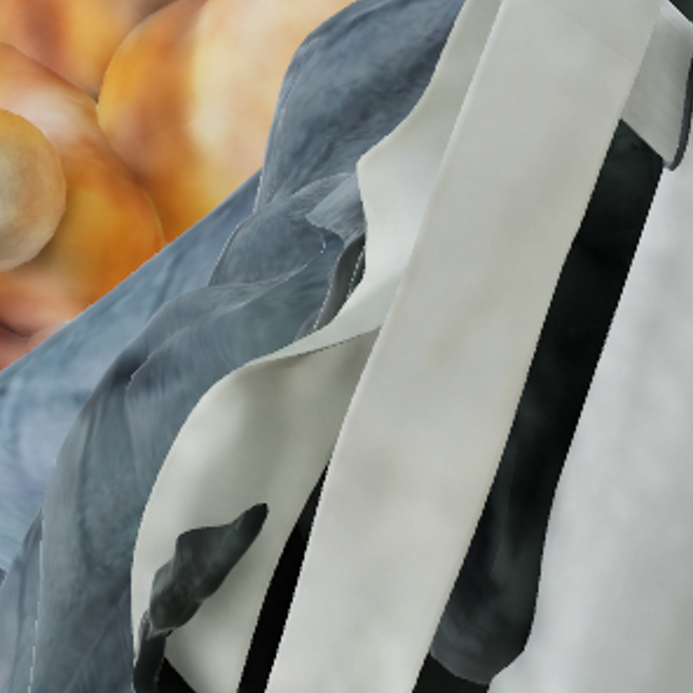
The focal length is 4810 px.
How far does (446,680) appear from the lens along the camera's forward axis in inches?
48.59

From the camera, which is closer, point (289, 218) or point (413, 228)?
point (413, 228)

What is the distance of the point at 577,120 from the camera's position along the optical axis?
0.692 meters

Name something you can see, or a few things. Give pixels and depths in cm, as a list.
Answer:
- white tote bag (368, 614): 76.6 cm

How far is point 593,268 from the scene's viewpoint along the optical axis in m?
0.775

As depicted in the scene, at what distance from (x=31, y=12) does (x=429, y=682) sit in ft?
2.136

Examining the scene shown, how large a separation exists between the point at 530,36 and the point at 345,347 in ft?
0.385

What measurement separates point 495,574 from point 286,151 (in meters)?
0.201

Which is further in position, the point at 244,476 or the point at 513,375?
the point at 244,476

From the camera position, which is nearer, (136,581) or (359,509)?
(359,509)

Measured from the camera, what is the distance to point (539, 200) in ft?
2.308

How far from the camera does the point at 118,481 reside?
3.036ft

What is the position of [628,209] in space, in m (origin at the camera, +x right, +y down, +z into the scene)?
(0.045, -0.022, 0.773)

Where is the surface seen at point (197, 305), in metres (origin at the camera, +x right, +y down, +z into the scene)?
(-0.028, -0.008, 0.920)

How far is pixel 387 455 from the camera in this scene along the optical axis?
0.743m

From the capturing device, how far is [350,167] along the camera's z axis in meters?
0.935

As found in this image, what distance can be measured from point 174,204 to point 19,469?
60.5 centimetres

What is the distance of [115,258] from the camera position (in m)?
1.768
